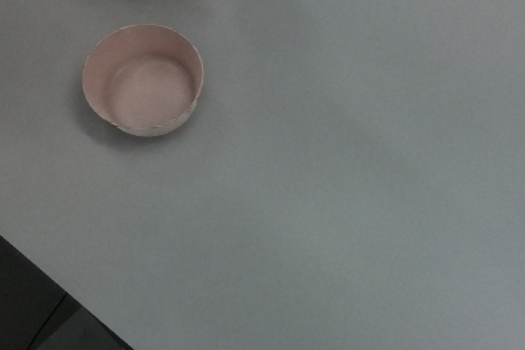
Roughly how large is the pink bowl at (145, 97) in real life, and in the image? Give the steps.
Actual size ≈ 12.3 cm
Opposite edges: (91, 51), (196, 104)
Size in pixels = sqrt((196 - 91)^2 + (104 - 51)^2) = 118 px
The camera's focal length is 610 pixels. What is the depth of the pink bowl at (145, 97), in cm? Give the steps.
Depth = focal length * actual size / size in pixels = 610 * 12.3 / 118 = 63.6 cm
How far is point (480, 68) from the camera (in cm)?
69.1
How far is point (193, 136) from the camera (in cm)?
64.0
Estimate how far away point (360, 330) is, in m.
0.585
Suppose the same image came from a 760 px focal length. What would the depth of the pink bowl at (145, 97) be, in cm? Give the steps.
Depth = focal length * actual size / size in pixels = 760 * 12.3 / 118 = 79.2 cm
